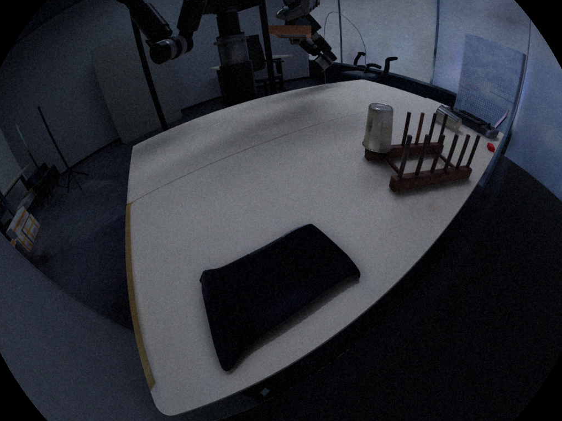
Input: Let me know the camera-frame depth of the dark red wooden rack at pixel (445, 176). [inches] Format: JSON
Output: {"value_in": 12.4}
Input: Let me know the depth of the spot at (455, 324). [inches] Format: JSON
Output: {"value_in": 28.7}
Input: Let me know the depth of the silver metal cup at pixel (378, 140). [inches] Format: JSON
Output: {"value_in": 14.1}
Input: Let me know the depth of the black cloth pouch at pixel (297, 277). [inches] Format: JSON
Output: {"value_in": 8.4}
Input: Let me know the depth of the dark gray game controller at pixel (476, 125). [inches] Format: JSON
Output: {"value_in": 19.3}
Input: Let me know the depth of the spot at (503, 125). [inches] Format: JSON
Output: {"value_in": 38.5}
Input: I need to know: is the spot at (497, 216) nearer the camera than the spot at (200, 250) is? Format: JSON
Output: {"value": false}
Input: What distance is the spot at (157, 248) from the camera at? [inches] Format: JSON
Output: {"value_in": 11.5}
